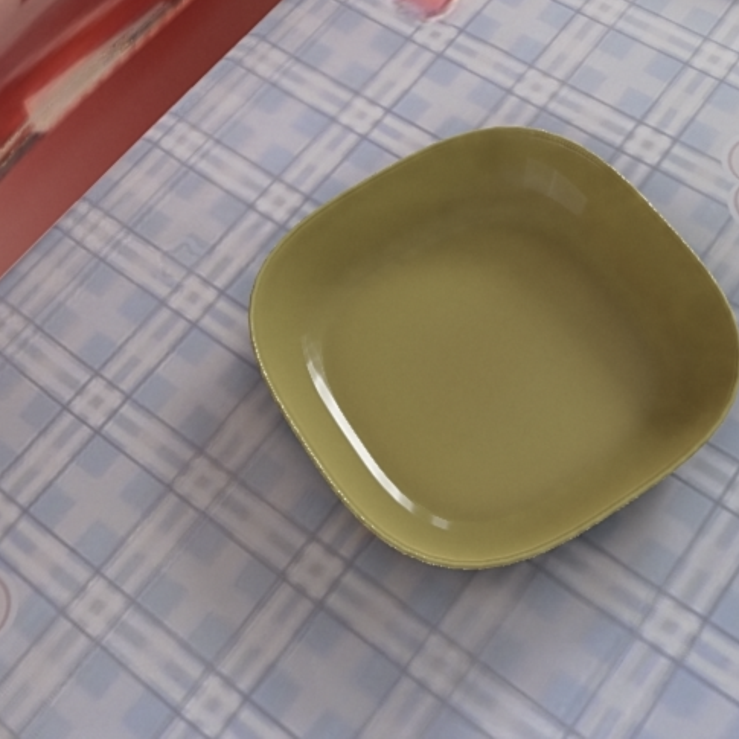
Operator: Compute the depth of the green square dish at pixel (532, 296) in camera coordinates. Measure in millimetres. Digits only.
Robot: 408
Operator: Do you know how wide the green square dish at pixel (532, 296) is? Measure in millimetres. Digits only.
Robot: 146
